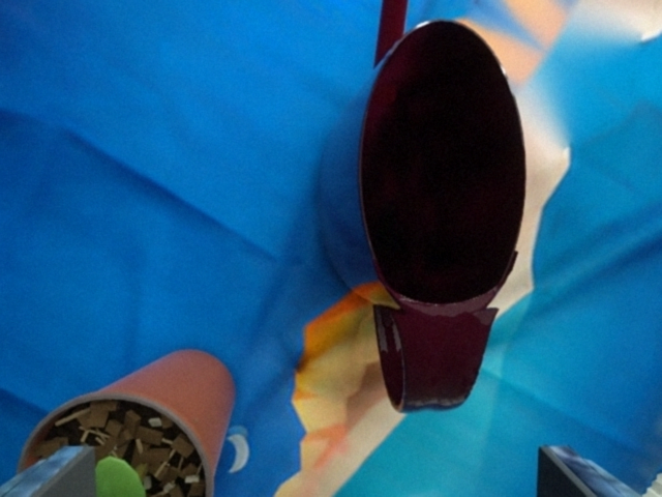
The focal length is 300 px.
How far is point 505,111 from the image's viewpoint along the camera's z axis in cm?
13.4

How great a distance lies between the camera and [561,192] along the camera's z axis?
0.269 m

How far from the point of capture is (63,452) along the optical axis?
0.203 feet

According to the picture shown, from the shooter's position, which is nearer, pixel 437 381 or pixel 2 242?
pixel 437 381

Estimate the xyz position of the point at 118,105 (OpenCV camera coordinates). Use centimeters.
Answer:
(-18.0, -12.2, 25.7)

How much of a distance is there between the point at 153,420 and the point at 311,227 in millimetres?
173

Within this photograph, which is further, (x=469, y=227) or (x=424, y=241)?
(x=424, y=241)

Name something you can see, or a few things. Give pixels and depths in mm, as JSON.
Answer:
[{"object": "dark red watering can", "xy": [407, 116], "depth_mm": 257}]

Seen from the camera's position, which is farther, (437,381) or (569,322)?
(569,322)

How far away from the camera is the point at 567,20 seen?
0.259 meters

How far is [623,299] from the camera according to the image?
277 millimetres

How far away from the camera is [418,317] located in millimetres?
129

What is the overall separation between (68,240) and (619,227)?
0.483 m

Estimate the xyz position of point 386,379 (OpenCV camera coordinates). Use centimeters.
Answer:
(3.8, 9.0, 20.8)

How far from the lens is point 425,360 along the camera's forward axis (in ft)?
0.437

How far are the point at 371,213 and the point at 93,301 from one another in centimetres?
25.8

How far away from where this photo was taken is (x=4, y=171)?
252 millimetres

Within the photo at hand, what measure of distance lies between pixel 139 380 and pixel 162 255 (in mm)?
109
